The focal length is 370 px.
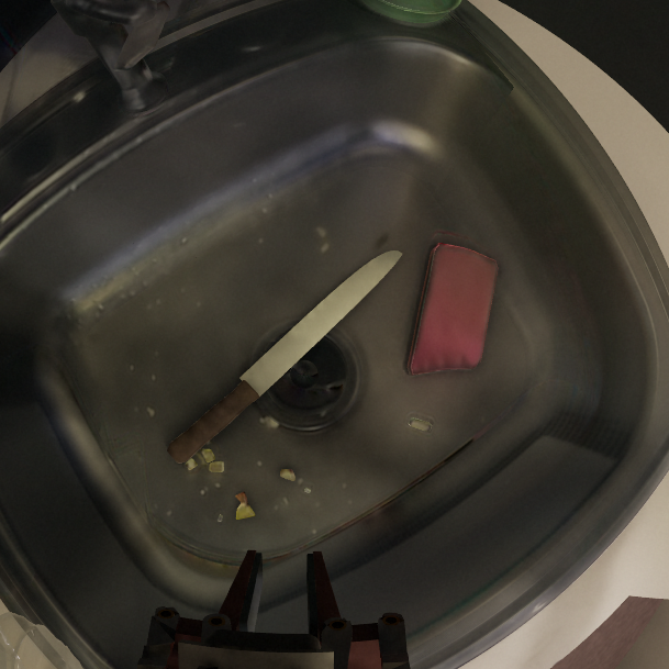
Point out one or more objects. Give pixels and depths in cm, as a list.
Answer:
- clear plastic bag (38, 634): 14.3 cm
- pink sponge (464, 303): 36.5 cm
- knife (259, 372): 34.1 cm

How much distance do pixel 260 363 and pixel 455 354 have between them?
0.636 ft

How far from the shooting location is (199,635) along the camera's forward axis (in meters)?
0.089

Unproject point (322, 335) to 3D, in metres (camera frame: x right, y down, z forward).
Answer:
(-0.012, 0.001, 0.352)

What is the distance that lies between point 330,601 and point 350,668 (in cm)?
3.1

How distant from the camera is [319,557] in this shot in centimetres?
15.7

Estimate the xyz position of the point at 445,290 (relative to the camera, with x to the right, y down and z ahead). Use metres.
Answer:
(0.115, -0.044, 0.363)

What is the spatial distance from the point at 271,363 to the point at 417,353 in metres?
0.143

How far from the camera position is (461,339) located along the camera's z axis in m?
0.361

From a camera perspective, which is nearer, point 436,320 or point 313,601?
point 313,601

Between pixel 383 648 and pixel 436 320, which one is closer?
pixel 383 648

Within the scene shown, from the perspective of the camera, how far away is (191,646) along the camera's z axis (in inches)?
1.73

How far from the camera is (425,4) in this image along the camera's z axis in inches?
8.92

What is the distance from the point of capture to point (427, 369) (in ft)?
1.163

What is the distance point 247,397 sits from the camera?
0.333 metres

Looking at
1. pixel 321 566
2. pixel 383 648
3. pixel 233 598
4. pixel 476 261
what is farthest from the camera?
pixel 476 261

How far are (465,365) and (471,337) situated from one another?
2.9 cm

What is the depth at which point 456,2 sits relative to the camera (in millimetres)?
221
